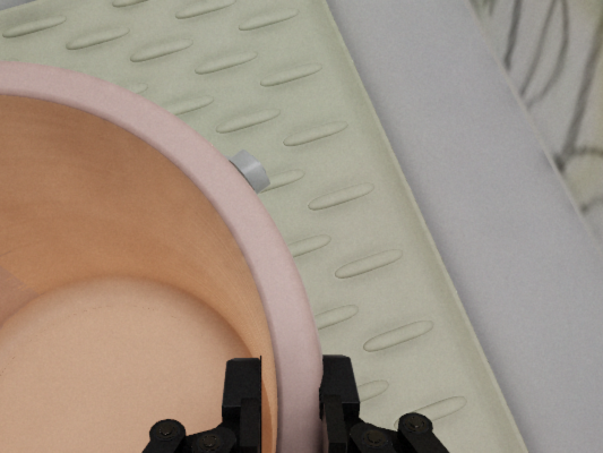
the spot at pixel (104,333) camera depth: 12.6in
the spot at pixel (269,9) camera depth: 16.1in
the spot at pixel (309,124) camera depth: 15.1in
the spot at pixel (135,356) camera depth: 12.5in
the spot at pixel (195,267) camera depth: 10.6in
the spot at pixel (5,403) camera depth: 12.3in
